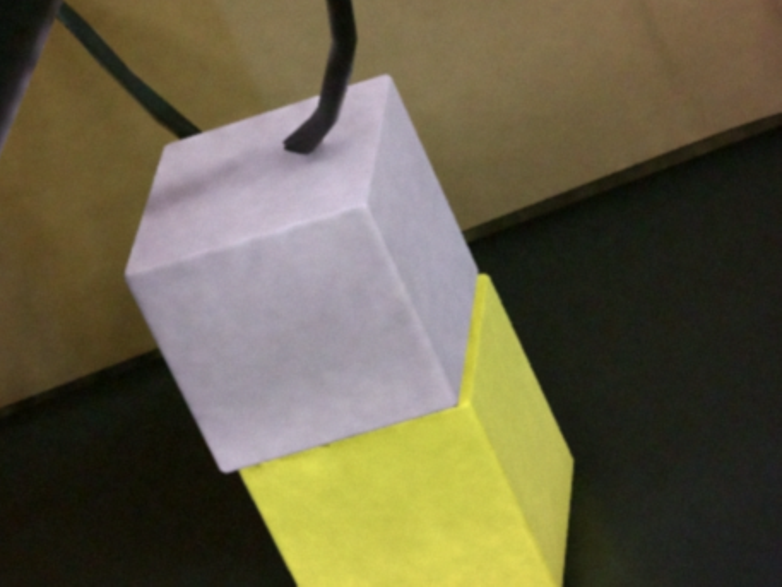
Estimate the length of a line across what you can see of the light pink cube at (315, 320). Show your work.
Real size ≈ 4.8 cm
Edges: (251, 118), (353, 436)
Size in pixels = √((353 - 251)² + (436 - 118)²) = 334 px
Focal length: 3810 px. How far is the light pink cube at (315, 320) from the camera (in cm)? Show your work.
Distance = focal length × real size / size in pixels = 3810 × 4.8 / 334 = 54.8 cm
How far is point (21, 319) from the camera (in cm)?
62.2
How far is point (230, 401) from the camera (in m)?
0.52
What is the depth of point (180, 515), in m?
0.59
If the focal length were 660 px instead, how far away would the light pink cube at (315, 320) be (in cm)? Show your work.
Distance = focal length × real size / size in pixels = 660 × 4.8 / 334 = 9.5 cm
